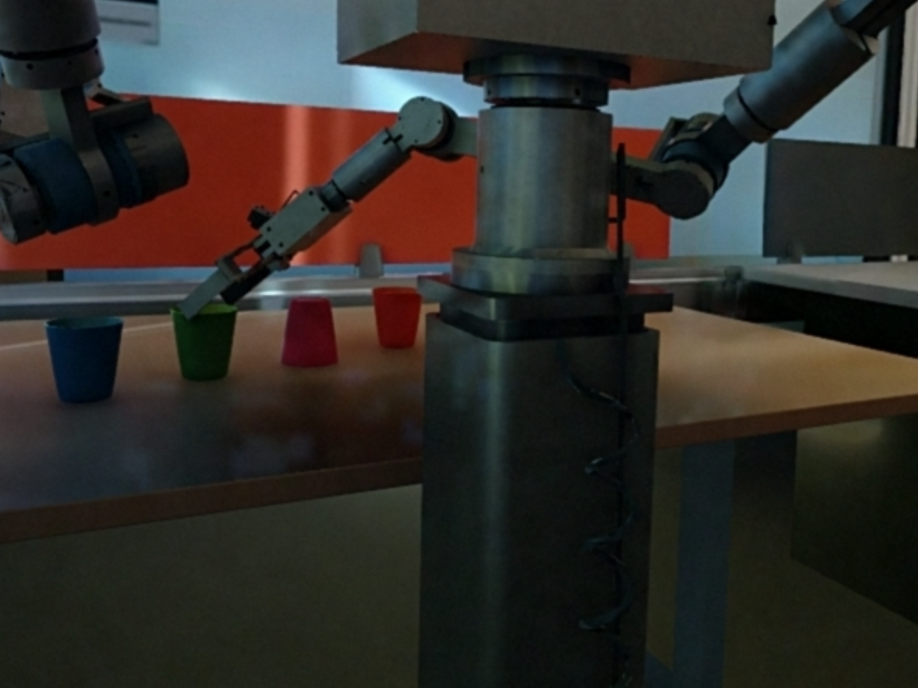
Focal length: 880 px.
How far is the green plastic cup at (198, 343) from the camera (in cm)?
100.4
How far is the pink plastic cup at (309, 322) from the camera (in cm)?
117.7
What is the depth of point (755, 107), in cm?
89.5
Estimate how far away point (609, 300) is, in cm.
60.5
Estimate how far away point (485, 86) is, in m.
0.64
